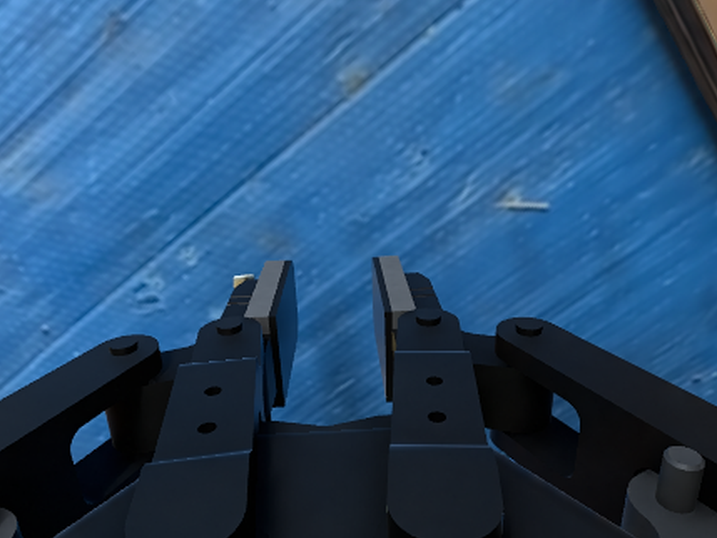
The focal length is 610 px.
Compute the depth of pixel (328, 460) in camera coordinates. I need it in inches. roughly 3.2 inches
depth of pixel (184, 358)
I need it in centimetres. roughly 11.8 centimetres
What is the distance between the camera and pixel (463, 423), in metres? roughly 0.078 metres
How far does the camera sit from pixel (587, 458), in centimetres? roughly 9.6 centimetres
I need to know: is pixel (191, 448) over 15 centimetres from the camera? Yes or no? no
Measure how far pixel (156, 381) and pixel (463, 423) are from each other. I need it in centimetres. roughly 5.9 centimetres
